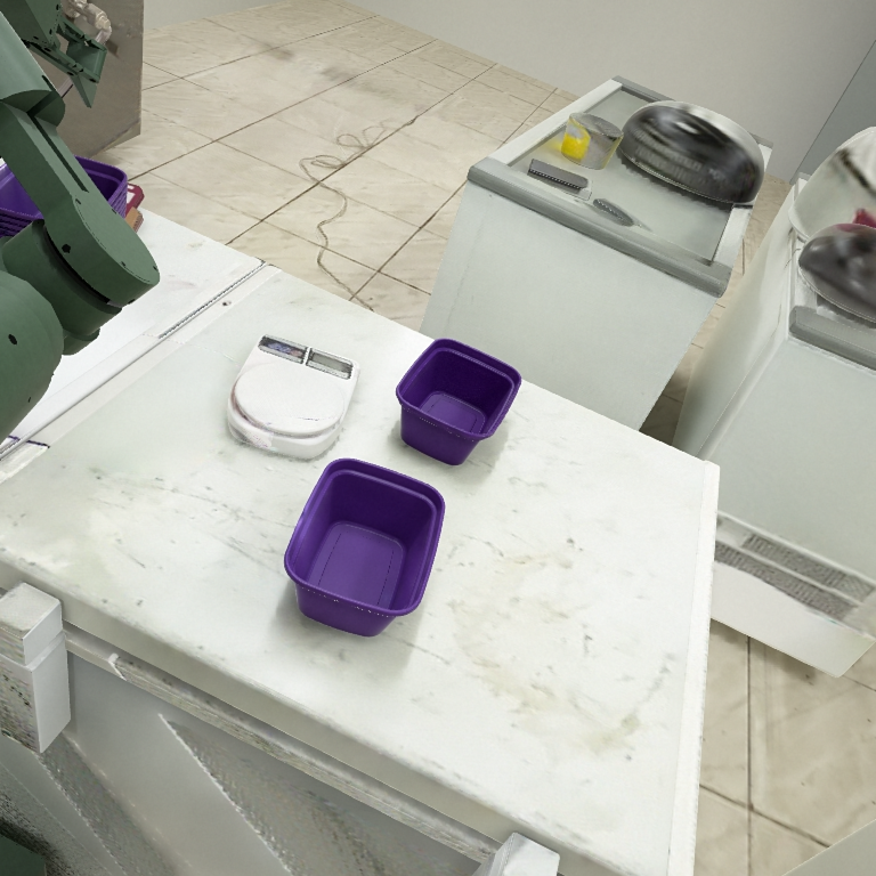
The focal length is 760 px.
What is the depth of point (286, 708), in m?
0.623
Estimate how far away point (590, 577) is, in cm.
82.1
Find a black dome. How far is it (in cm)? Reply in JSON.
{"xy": [695, 164], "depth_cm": 186.7}
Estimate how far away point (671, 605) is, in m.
0.824
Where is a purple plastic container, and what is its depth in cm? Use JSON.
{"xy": [447, 420], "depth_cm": 94.9}
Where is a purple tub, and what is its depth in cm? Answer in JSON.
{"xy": [365, 581], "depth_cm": 72.8}
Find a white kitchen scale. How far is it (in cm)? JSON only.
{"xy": [300, 404], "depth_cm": 84.3}
